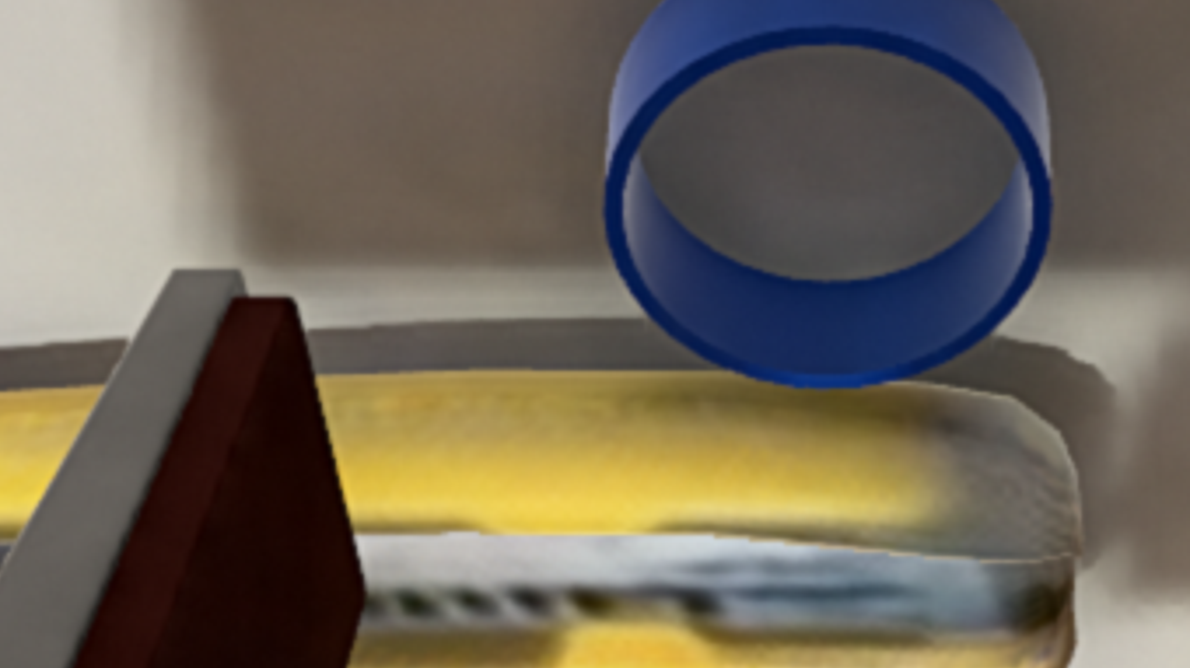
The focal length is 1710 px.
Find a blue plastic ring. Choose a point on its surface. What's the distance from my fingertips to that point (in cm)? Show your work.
Where the fingertips would meet: at (790, 450), depth ≈ 9.5 cm
Blue plastic ring: at (782, 309), depth ≈ 13.6 cm
Forward = object depth - fingertip depth = 13.6 - 9.5 = 4.1 cm
Right of the fingertips ≈ -0.1 cm
Down from the fingertips ≈ -0.7 cm
Total distance = sqrt(forward^2 + right^2 + down^2) = sqrt(4.1^2 + (-0.1)^2 + (-0.7)^2) = 4.2 cm
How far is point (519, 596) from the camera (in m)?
0.15
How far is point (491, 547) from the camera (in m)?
0.14
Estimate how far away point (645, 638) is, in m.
0.15
